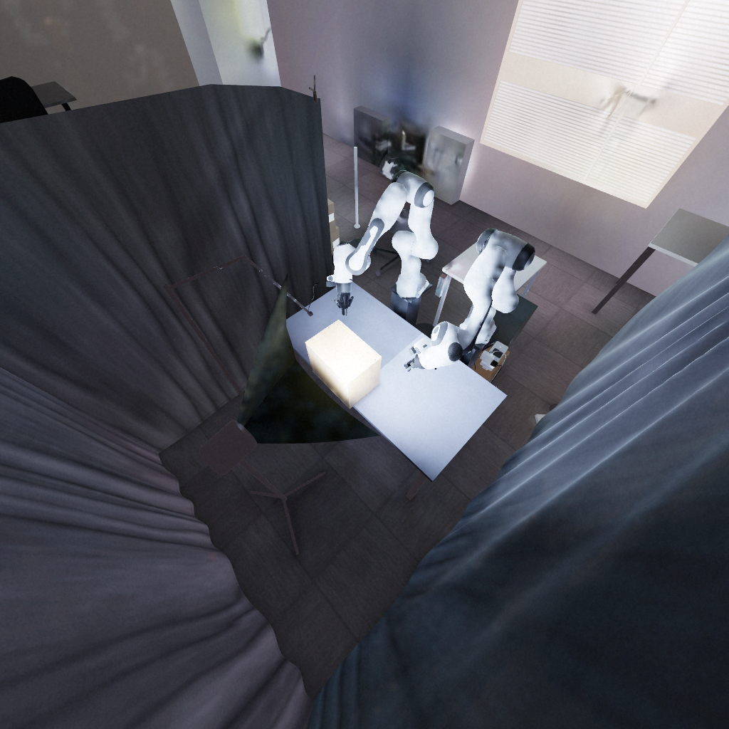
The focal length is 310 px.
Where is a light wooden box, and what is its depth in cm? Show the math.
Location: (349, 354)
Endpoints: (316, 334), (372, 390)
Span in pixels = √((372 - 316)² + (390 - 334)²) = 79 px
True span ≈ 39.4 cm
Distance from the camera = focal length × true span / span in pixels = 310 × 39.4 / 79 = 154.6 cm
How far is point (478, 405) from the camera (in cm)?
157.0
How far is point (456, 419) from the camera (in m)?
1.528
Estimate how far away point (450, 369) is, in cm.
168.4
